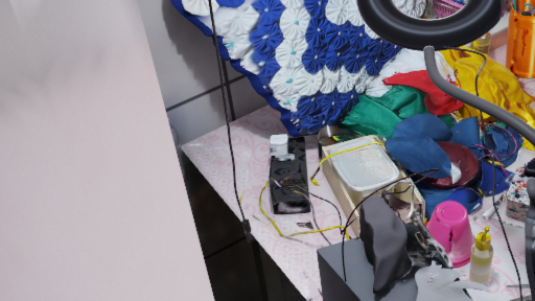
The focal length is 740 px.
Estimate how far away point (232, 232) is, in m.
1.766
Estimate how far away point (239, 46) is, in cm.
128.4
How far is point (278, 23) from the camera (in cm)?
127.0
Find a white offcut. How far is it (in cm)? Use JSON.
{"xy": [433, 286], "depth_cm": 98.4}
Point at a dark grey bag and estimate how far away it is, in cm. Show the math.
Position in the image: (382, 227)
Edges: (374, 196), (394, 280)
Size in pixels = sqrt((394 - 374)^2 + (280 - 196)^2) = 86 px
Actual size: about 11.6 cm
Depth = focal length * actual size / size in pixels = 740 * 11.6 / 86 = 99.8 cm
